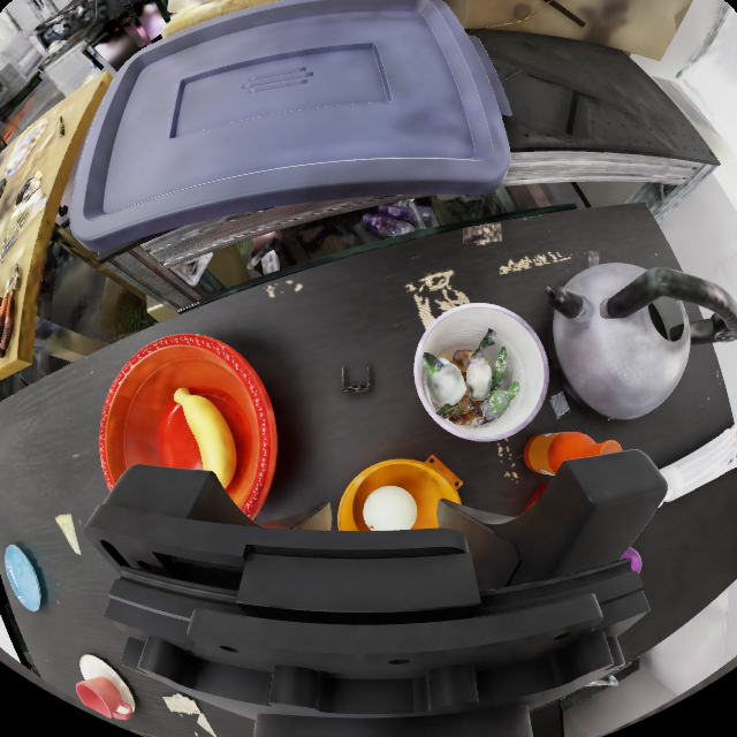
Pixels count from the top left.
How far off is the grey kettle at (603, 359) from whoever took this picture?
220 mm.
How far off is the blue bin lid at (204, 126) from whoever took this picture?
222 mm.
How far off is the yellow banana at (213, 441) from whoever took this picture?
256 mm.
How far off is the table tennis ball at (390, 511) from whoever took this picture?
229 mm.
